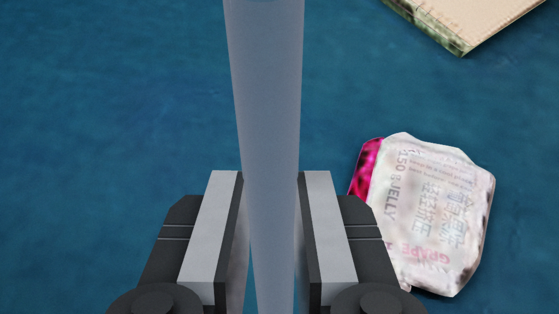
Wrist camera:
[request] Taking depth into account, what's the distance between the notebook @ (x=396, y=8) and point (x=220, y=277)? Answer in a sentence.
[reply] A straight line from the notebook @ (x=396, y=8) to point (x=220, y=277) would be 47.8 cm long.
[request] Which is closer to the camera if you compare the notebook @ (x=396, y=8) and point (x=144, y=272)? Answer in a sentence.
[reply] Of the two, the notebook @ (x=396, y=8) and point (x=144, y=272), the one nearest the camera is point (x=144, y=272).
[request] Give me the depth of point (x=48, y=62). Answer in a sentence.
[reply] Point (x=48, y=62) sits 46.5 cm from the camera.
[request] Which is more close to camera, point (x=220, y=277) or point (x=450, y=15)? Answer in a sentence.
[reply] For point (x=220, y=277) versus point (x=450, y=15), closer to the camera is point (x=220, y=277).
[request] What's the depth of point (x=192, y=5) in this frame? Answer in a sentence.
[reply] Point (x=192, y=5) is at a depth of 50.8 cm.
[request] Point (x=367, y=234) is how far from the camera? Answer in a sentence.
[reply] The camera depth at point (x=367, y=234) is 8.8 cm.
